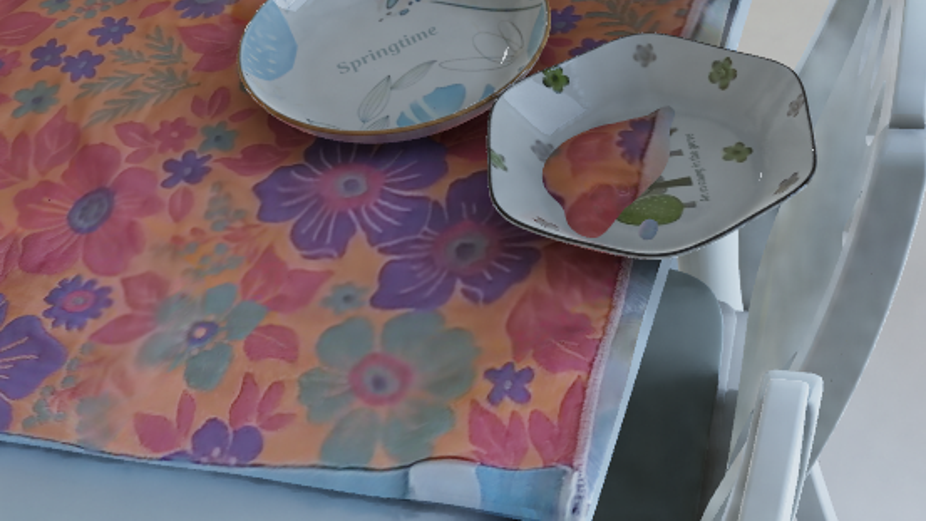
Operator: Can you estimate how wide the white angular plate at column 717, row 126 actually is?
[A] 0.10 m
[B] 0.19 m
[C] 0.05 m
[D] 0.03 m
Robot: B
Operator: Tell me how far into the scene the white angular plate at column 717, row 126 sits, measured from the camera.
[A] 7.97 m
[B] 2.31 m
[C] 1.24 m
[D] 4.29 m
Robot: C
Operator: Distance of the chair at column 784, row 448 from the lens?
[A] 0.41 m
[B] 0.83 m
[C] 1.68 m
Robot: B
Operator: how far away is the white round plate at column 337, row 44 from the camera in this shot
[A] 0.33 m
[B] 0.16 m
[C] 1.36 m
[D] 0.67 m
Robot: C
